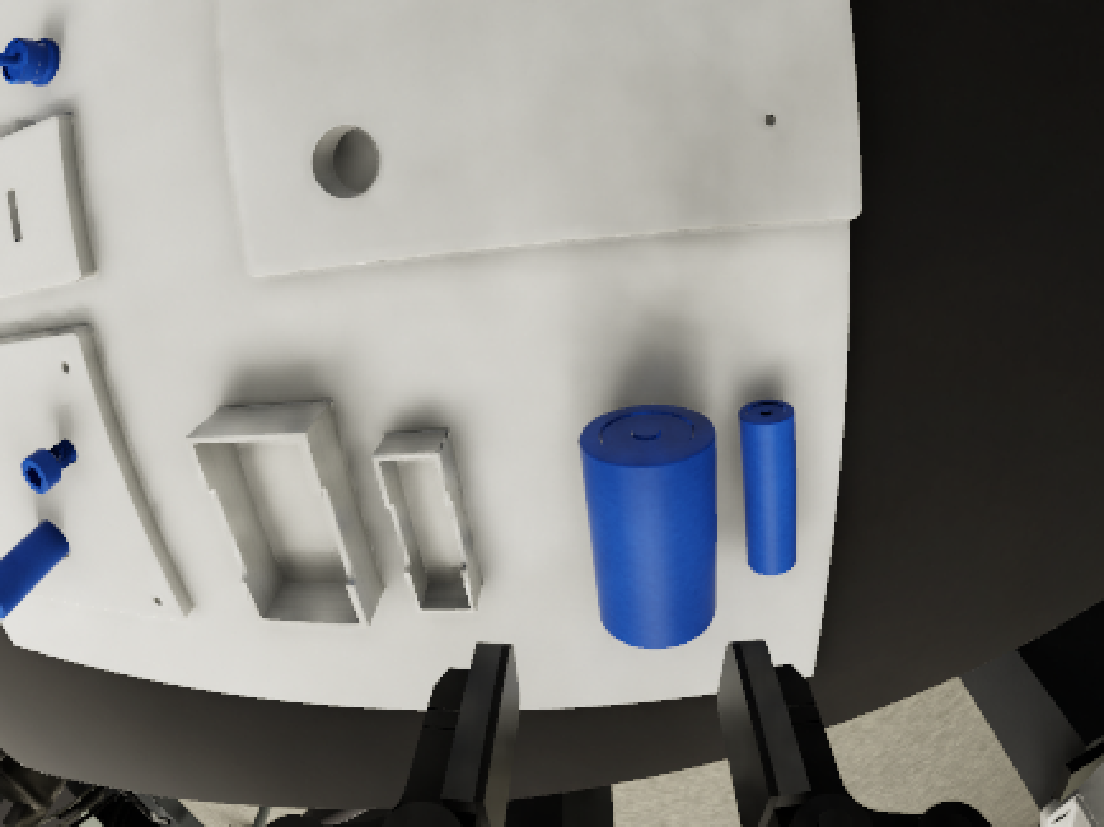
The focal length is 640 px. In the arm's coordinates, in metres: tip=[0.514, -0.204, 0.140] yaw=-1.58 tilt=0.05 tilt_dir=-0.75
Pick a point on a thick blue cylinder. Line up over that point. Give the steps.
Thick blue cylinder: pixel (649, 477)
Going straight down, the gripper lands at: (609, 563)
Error right in the image ≈ 0.009 m
Error up in the image ≈ 0.027 m
Image right, in the arm's axes = (cos(yaw), sin(yaw)) = (cos(-1.58), sin(-1.58)) = (-0.009, -1.000)
Image up, in the arm's axes = (-sin(yaw), cos(yaw)) = (1.000, -0.009)
Move = error right × image right + error up × image up = 0.009 × (-0.009, -1.000) + 0.027 × (1.000, -0.009) = (0.027, -0.009) m
Goal = tip + move = (0.514, -0.204) + (0.027, -0.009) = (0.541, -0.213) m
Distance to move = √(0.027² + (-0.009)²) = 0.028 m
Lined up to begin with (within 0.02 m)? 0.028 ≥ 0.02, so no
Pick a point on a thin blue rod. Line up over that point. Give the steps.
Thin blue rod: pixel (769, 451)
Going straight down, the gripper lands at: (609, 563)
Error right in the image ≈ 0.042 m
Error up in the image ≈ 0.022 m
Image right, in the arm's axes = (cos(yaw), sin(yaw)) = (cos(-1.58), sin(-1.58)) = (-0.009, -1.000)
Image up, in the arm's axes = (-sin(yaw), cos(yaw)) = (1.000, -0.009)
Move = error right × image right + error up × image up = 0.042 × (-0.009, -1.000) + 0.022 × (1.000, -0.009) = (0.022, -0.042) m
Goal = tip + move = (0.514, -0.204) + (0.022, -0.042) = (0.536, -0.246) m
Distance to move = √(0.022² + (-0.042)²) = 0.047 m
Lined up to begin with (within 0.02 m)? 0.047 ≥ 0.02, so no
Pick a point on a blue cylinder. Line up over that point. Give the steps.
Blue cylinder: pixel (16, 581)
Going straight down, the gripper lands at: (609, 563)
Error right in the image ≈ -0.201 m
Error up in the image ≈ -0.026 m
Image right, in the arm's axes = (cos(yaw), sin(yaw)) = (cos(-1.58), sin(-1.58)) = (-0.009, -1.000)
Image up, in the arm's axes = (-sin(yaw), cos(yaw)) = (1.000, -0.009)
Move = error right × image right + error up × image up = -0.201 × (-0.009, -1.000) + (-0.026) × (1.000, -0.009) = (-0.024, 0.201) m
Goal = tip + move = (0.514, -0.204) + (-0.024, 0.201) = (0.490, -0.003) m
Distance to move = √((-0.024)² + 0.201²) = 0.202 m
Lined up to begin with (within 0.02 m)? 0.202 ≥ 0.02, so no
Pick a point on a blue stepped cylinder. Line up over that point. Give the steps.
Blue stepped cylinder: pixel (21, 67)
Going straight down, the gripper lands at: (609, 563)
Error right in the image ≈ -0.168 m
Error up in the image ≈ 0.135 m
Image right, in the arm's axes = (cos(yaw), sin(yaw)) = (cos(-1.58), sin(-1.58)) = (-0.009, -1.000)
Image up, in the arm's axes = (-sin(yaw), cos(yaw)) = (1.000, -0.009)
Move = error right × image right + error up × image up = -0.168 × (-0.009, -1.000) + 0.135 × (1.000, -0.009) = (0.137, 0.167) m
Goal = tip + move = (0.514, -0.204) + (0.137, 0.167) = (0.651, -0.037) m
Distance to move = √(0.137² + 0.167²) = 0.216 m
Lined up to begin with (within 0.02 m)? 0.216 ≥ 0.02, so no
